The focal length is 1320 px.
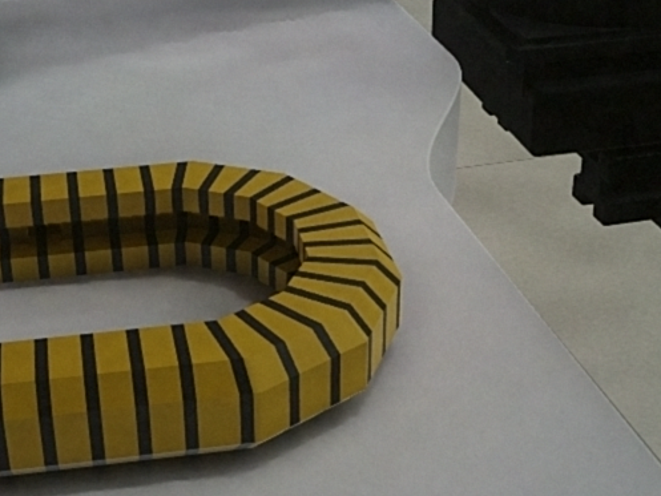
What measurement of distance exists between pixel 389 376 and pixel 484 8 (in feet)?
0.673

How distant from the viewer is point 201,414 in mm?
152

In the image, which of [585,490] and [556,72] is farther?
[556,72]

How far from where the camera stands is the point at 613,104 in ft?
1.116

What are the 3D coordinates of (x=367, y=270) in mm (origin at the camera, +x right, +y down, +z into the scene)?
(5, 3, 171)

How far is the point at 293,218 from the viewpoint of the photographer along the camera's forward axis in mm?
184

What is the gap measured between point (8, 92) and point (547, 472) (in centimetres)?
15.1

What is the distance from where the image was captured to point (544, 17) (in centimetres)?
34.5

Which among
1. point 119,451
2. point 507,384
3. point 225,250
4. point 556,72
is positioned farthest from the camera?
point 556,72

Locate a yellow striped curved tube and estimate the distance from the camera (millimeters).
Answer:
(314, 322), 160 millimeters

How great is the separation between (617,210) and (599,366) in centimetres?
121.0

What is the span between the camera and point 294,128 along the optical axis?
246 mm

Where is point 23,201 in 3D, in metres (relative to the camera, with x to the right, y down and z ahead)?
(-0.044, -0.007, 0.189)

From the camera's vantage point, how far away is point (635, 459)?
15.9cm

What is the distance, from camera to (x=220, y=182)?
19.4cm

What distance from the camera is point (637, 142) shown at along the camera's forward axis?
347 mm

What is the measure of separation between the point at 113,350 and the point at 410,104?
0.117 metres

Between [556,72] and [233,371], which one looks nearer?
[233,371]
